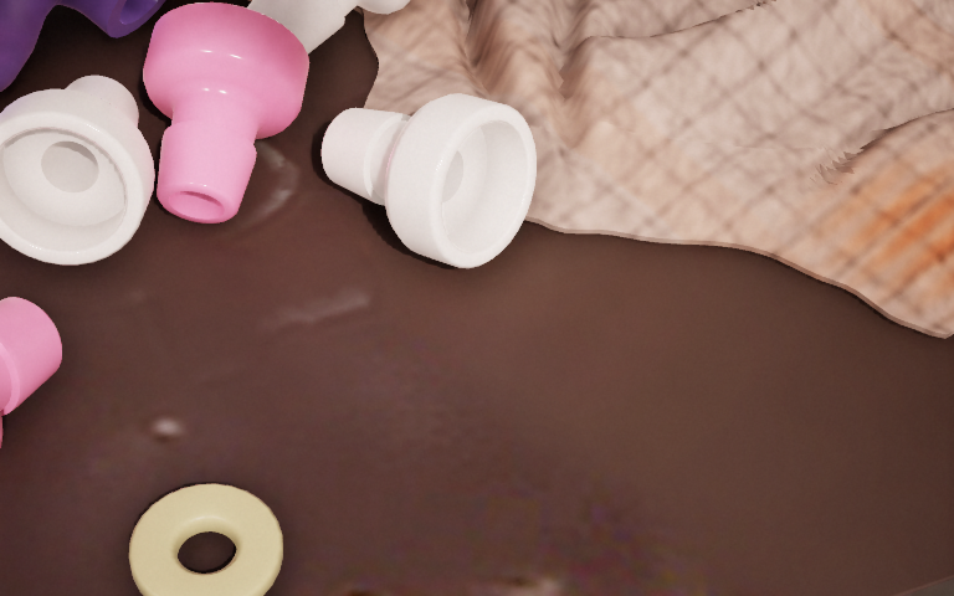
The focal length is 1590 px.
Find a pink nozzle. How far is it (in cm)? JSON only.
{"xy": [231, 91], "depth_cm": 23.7}
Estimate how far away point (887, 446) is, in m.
0.22
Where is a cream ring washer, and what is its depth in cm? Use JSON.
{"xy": [152, 579], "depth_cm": 19.5}
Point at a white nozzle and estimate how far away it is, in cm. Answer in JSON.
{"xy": [450, 207], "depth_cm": 23.8}
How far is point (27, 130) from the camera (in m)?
0.23
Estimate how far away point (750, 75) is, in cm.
25.5
